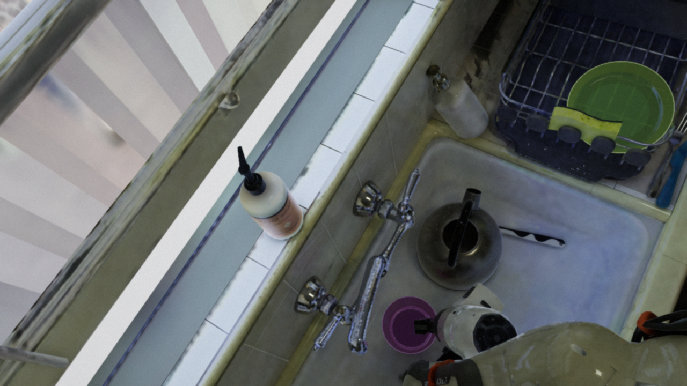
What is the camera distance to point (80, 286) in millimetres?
507

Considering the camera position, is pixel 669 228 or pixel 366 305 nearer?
pixel 366 305

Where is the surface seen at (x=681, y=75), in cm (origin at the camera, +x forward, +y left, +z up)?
(109.0, -72.2, 25.2)

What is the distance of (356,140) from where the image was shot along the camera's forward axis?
32.98 inches

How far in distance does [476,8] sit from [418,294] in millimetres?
644

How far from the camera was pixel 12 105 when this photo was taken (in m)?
0.409

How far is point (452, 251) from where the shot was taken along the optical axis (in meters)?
0.974

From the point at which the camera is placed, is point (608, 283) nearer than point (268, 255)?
No

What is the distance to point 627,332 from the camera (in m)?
0.900

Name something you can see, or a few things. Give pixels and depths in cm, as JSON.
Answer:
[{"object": "silver fork", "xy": [677, 134], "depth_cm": 103.4}, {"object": "window sash", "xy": [214, 117], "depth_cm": 57.4}, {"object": "steel kettle", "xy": [462, 233], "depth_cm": 96.6}, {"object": "grey rod", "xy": [16, 354], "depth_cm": 36.1}, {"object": "soap pump bottle", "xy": [451, 101], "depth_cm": 99.4}]

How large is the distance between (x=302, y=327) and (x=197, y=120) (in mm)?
531

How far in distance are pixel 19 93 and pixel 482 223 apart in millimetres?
873

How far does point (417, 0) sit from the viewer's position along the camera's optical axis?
3.069 feet

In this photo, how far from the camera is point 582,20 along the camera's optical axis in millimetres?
1169

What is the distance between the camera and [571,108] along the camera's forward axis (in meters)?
0.903

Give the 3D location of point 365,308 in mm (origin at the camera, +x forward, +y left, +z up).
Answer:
(816, -36, -185)

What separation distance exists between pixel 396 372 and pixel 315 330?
23.4 centimetres

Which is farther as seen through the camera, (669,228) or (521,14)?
(521,14)
